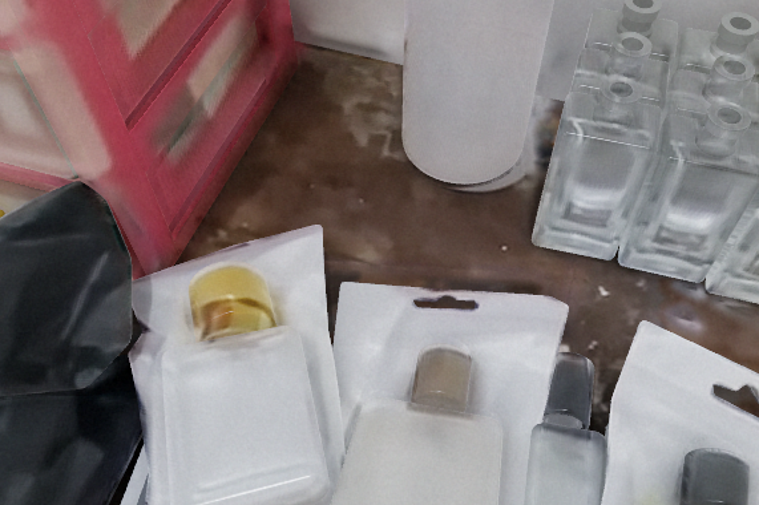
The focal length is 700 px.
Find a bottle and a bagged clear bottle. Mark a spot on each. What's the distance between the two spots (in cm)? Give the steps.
Bottle: pixel (573, 464), depth ≈ 21.0 cm
Bagged clear bottle: pixel (242, 455), depth ≈ 19.8 cm
Difference in the image plane ≈ 9.7 cm
Depth difference = 21.0 − 19.8 = 1.2 cm
Distance = √(difference in the image plane² + depth difference²) = √(9.7² + 1.2²) = 9.8 cm
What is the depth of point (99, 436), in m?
0.23
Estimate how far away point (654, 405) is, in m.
0.21
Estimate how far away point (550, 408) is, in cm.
22.0
